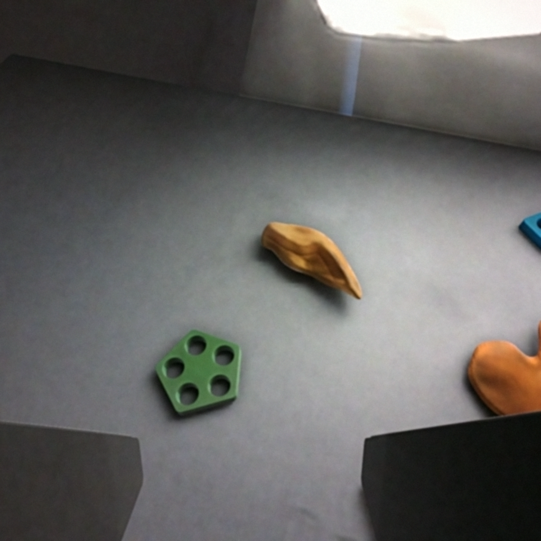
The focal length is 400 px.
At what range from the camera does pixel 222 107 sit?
0.379 metres

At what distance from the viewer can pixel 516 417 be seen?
36mm

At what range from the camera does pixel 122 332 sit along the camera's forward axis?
10.34 inches

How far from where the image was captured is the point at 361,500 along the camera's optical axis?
0.211m

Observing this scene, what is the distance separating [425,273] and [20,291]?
0.281m

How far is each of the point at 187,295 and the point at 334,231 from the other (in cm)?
11.8

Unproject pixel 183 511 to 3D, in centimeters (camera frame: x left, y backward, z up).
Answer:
(4.5, -21.0, -12.5)

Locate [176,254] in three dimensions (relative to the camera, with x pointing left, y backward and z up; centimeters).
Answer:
(6.8, -29.3, 1.1)

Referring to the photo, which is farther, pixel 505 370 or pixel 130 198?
pixel 130 198

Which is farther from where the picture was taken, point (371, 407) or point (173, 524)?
point (371, 407)

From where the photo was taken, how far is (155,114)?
0.375 meters

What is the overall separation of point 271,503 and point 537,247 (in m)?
0.250

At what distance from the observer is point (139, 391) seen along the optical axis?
242 mm

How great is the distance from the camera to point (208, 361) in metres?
0.243

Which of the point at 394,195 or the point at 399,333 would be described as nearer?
the point at 399,333

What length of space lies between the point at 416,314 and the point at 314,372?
0.260 ft

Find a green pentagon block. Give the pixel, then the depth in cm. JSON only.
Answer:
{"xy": [195, 366], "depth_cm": 24.1}

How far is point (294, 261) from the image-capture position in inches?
10.64
